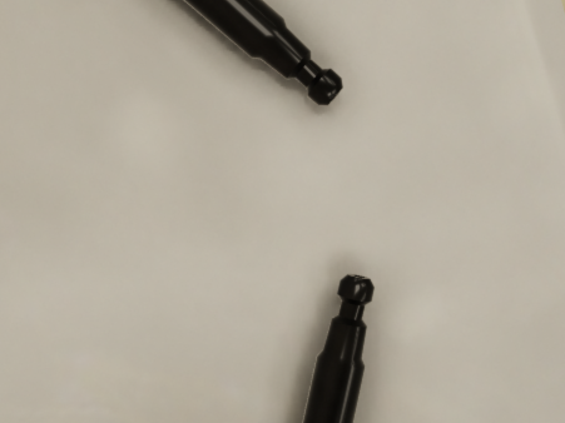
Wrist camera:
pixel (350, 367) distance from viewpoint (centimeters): 15.3
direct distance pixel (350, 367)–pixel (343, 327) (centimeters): 0.6
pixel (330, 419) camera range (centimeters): 15.3
